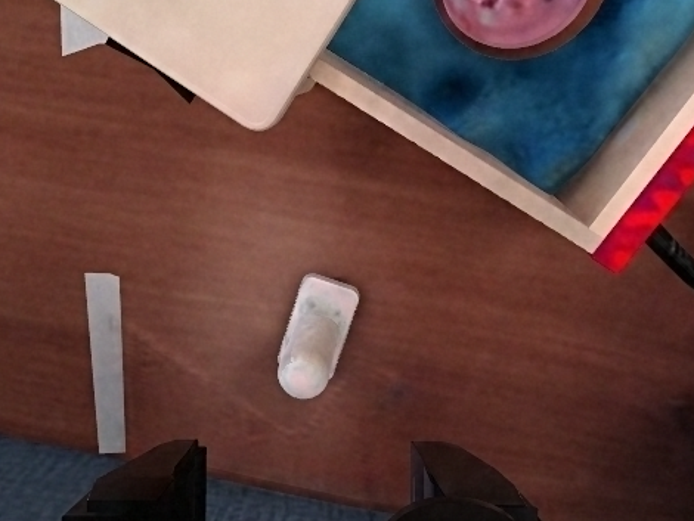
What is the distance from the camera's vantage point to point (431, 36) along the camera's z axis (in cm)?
21.5

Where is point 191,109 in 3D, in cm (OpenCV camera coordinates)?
(-6.6, -6.4, 27.3)

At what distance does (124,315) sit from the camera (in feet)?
1.000

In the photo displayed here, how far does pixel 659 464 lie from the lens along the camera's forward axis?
0.304 meters

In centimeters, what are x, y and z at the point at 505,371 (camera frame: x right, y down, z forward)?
(7.0, 4.9, 29.7)

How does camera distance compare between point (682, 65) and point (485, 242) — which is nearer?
point (682, 65)

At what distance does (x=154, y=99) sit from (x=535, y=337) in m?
0.194

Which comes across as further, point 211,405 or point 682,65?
point 211,405

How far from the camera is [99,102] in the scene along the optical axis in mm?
275

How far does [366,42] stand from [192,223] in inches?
4.52

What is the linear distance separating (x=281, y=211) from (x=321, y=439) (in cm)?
11.1

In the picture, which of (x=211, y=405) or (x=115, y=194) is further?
(x=211, y=405)

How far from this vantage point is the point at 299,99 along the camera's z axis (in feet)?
0.879

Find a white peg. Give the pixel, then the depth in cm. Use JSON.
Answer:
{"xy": [303, 334], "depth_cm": 26.4}

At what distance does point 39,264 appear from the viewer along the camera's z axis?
301 millimetres

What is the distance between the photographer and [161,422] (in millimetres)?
320

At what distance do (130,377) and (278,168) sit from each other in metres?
0.126

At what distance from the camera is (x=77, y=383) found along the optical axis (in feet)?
1.043
